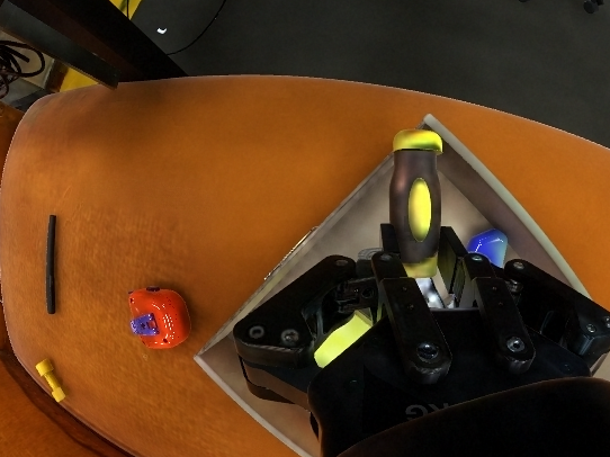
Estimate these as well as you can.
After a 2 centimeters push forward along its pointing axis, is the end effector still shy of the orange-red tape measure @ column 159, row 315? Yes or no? no
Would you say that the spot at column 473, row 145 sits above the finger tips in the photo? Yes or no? Yes.
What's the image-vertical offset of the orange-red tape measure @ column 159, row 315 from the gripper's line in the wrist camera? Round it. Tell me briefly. 8 centimeters down relative to the gripper axis.
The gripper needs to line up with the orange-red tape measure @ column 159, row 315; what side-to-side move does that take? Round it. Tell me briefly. My estimate is 20 centimeters left.
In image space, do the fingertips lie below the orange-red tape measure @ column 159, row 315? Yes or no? No.
